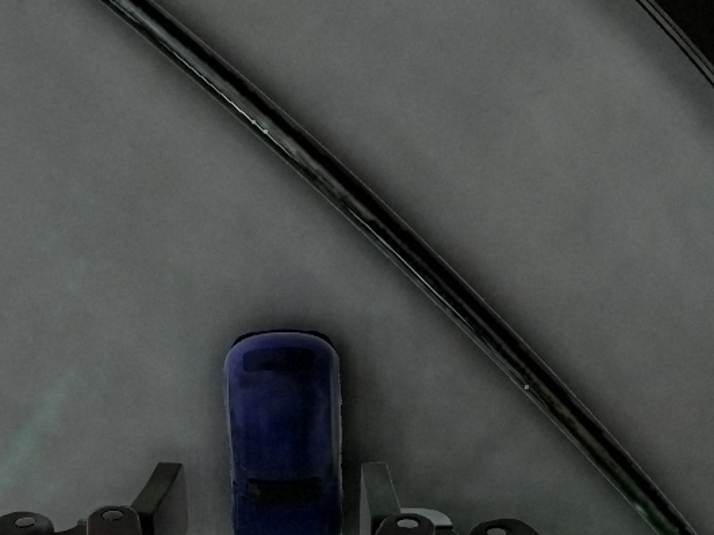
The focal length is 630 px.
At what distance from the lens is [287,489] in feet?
0.53

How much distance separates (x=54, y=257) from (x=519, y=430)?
155 millimetres

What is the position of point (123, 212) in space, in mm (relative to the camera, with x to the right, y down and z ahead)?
(-70, -17, 180)

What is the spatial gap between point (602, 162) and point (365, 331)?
9.2 cm

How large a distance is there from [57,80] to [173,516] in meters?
0.14

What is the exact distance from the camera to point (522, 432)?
18.7cm

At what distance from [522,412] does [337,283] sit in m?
0.07

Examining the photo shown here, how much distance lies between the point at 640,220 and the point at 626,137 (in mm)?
27

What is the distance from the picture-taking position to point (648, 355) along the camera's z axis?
189mm

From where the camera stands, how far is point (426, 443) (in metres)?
0.18

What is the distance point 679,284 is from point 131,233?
0.576ft

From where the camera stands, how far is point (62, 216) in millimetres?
178

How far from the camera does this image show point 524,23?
7.33 inches

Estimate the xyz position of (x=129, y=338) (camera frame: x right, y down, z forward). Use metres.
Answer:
(-0.069, 0.021, 0.180)

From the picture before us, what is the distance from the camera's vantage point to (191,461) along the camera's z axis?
0.18m

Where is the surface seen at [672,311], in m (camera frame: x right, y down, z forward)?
(0.105, 0.012, 0.190)

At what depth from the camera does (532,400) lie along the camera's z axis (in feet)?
0.61

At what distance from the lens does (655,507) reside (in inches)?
7.04
